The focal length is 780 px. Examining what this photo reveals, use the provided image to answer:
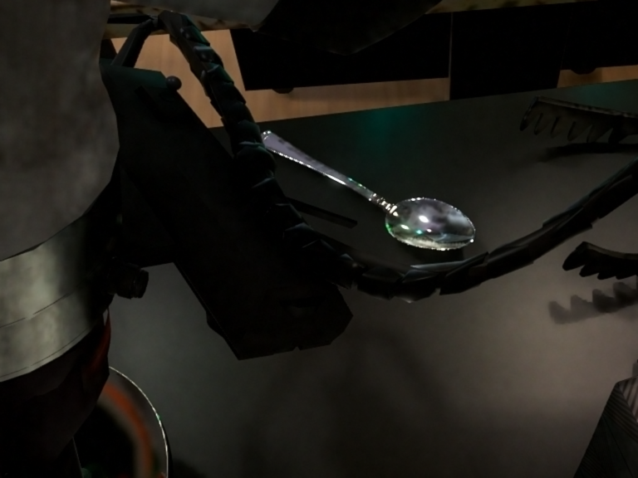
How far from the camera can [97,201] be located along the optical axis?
0.193 m

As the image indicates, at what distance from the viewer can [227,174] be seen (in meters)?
0.272

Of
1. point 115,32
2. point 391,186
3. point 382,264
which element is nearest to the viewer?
point 382,264

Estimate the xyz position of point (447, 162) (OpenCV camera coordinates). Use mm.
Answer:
(79, -47, 480)

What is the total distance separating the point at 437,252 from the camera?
17.51 inches

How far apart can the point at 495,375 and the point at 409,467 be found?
65 mm

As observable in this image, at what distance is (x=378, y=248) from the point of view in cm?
45.1

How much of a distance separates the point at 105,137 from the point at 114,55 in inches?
19.45

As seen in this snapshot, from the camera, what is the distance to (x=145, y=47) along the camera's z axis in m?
1.667

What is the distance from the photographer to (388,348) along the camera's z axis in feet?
1.360

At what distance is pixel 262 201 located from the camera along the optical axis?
0.254m

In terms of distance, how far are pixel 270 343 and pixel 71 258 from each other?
6.9 cm

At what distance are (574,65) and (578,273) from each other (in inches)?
8.84

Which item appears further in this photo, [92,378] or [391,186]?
[391,186]

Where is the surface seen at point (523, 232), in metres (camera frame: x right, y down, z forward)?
(0.117, -0.004, 0.446)

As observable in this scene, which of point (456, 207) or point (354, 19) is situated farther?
point (456, 207)

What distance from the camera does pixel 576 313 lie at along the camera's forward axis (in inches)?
16.32
